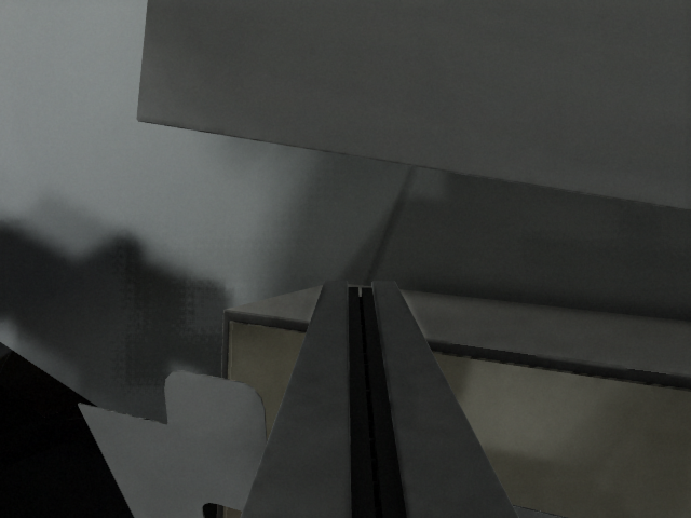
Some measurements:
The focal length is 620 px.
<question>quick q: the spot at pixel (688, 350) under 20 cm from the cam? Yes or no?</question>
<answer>Yes.</answer>
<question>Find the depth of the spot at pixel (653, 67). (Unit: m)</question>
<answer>Around 0.109 m.</answer>
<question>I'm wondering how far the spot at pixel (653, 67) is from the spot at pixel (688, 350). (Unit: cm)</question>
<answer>Around 9.4 cm.</answer>
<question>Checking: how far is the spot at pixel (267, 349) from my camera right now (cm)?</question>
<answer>Around 22.2 cm.</answer>
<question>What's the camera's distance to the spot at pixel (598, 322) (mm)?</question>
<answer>Around 206 mm.</answer>
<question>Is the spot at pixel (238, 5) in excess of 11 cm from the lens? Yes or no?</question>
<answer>Yes.</answer>
